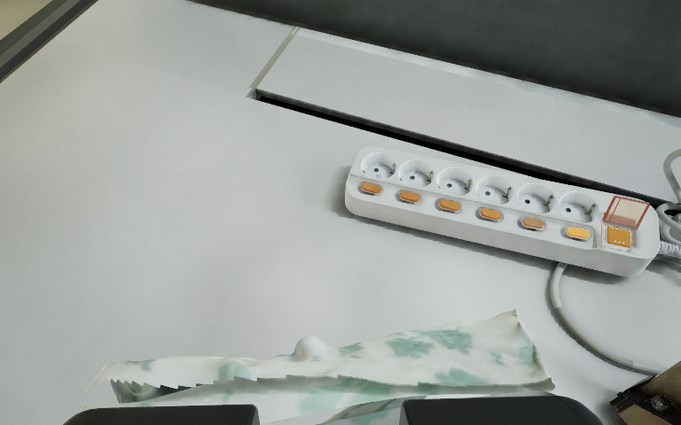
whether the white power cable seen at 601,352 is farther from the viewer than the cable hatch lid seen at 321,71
No

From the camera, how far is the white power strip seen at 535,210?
51.3 centimeters

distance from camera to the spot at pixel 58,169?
58.4 centimeters

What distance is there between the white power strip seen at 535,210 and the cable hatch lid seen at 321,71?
35.0 centimeters

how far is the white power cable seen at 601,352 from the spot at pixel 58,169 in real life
62.3 centimeters

